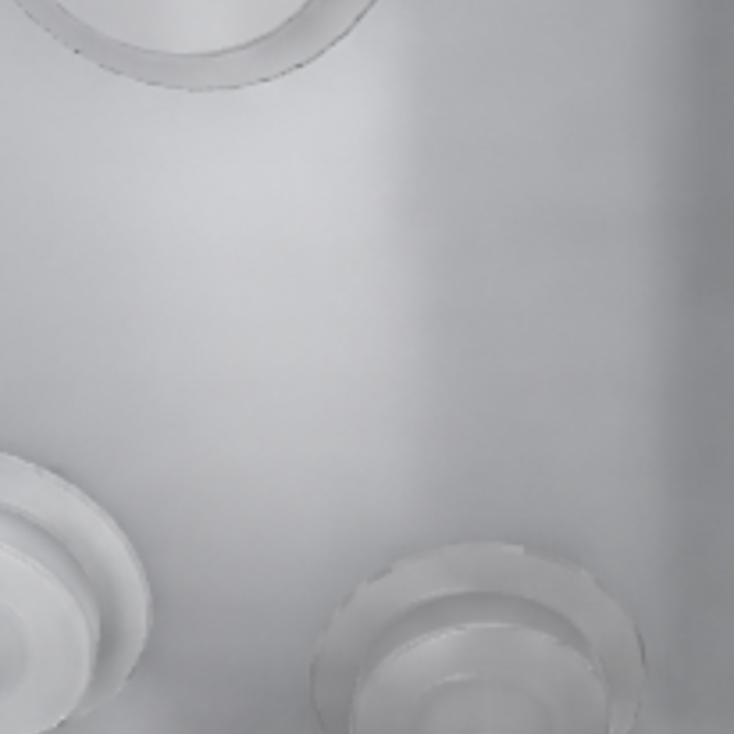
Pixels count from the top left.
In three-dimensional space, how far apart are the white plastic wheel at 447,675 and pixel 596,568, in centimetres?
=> 1.5 centimetres
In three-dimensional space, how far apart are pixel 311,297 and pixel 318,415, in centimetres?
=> 1.0 centimetres
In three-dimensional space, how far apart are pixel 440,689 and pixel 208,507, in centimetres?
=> 2.3 centimetres
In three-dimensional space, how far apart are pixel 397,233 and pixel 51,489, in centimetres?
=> 3.3 centimetres
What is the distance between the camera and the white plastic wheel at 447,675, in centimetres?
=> 11.4 centimetres
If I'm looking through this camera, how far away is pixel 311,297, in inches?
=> 4.3 inches
